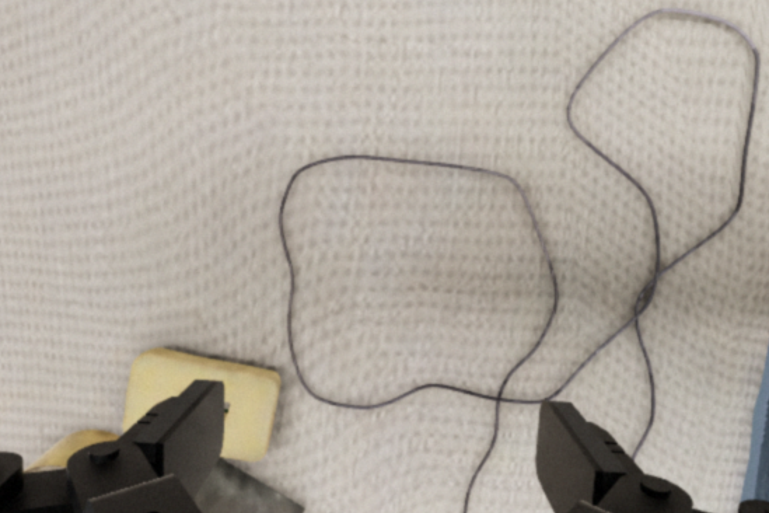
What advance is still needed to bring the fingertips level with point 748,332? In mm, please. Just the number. 262
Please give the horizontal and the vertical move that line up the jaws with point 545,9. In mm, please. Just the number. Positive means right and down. +113, -192
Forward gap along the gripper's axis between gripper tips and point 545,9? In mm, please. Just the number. 253
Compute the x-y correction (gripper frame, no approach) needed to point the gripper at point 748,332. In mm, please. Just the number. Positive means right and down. +282, +50
